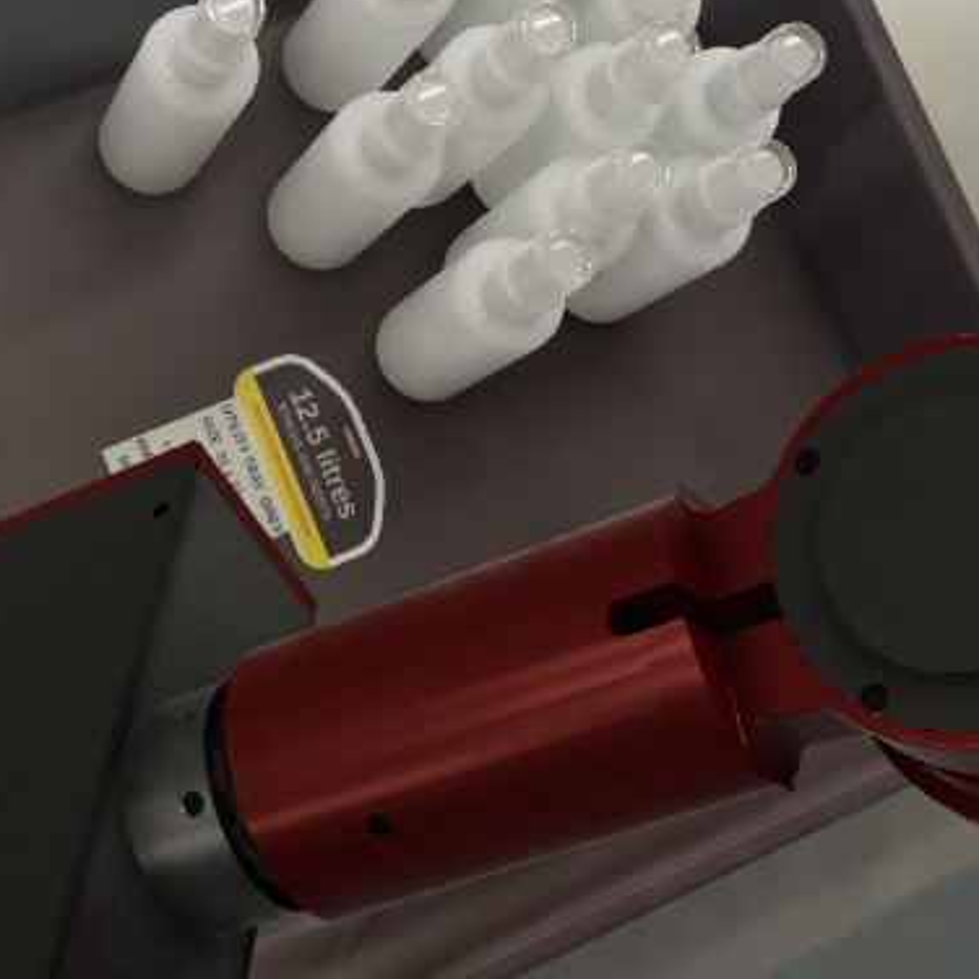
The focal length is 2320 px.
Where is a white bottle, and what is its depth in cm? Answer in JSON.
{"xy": [324, 201], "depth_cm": 77.8}
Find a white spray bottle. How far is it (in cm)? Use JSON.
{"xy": [134, 144], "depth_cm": 79.4}
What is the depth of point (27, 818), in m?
0.349
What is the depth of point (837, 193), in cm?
85.9
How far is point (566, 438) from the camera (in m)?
0.859
